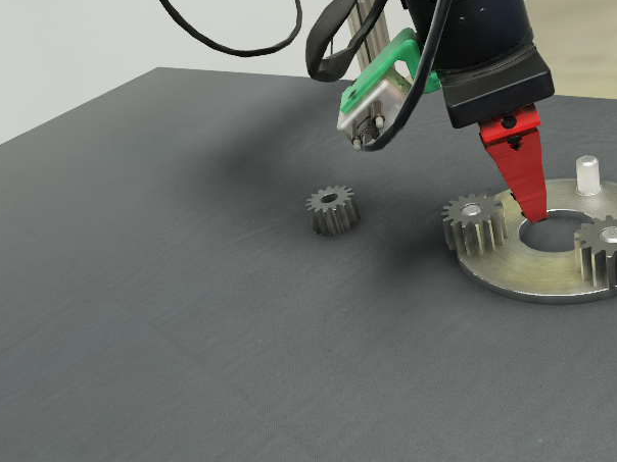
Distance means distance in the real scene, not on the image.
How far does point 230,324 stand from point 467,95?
241mm

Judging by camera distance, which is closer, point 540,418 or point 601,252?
point 540,418

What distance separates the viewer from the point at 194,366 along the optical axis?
423 mm

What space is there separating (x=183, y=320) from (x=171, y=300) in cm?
3.5

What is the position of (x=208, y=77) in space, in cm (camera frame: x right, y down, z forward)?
(-17.6, -27.2, 106.7)

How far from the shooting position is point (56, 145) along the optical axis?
3.229 feet

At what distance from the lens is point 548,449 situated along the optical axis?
0.978 ft

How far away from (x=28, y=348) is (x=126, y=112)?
0.61 meters

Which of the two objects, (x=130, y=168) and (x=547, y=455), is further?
(x=130, y=168)

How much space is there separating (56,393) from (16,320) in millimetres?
136

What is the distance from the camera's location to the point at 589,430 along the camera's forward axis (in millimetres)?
300

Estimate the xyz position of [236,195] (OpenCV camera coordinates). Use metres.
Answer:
(-0.075, -0.037, 0.632)

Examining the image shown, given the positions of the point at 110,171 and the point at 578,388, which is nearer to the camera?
the point at 578,388

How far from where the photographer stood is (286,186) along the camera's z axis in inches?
24.28

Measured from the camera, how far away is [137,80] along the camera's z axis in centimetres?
120.9

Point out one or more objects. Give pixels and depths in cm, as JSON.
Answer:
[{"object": "metal planetary gear", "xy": [589, 257], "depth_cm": 36.4}]

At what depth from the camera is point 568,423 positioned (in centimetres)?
30.6

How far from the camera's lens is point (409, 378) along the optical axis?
359mm
